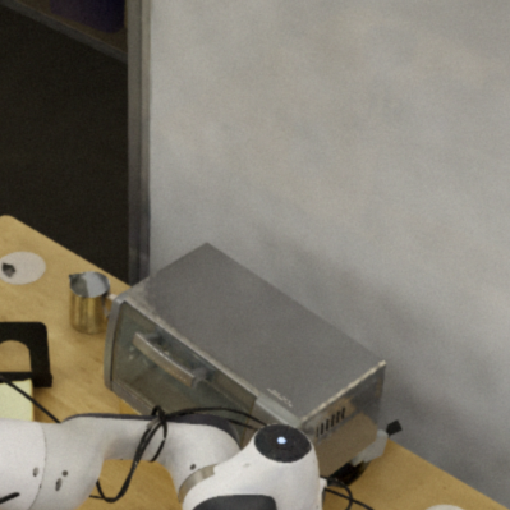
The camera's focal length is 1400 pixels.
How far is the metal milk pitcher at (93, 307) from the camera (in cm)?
242.8
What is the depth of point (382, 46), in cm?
212.3
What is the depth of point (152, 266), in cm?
279.6
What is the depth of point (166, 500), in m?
2.173
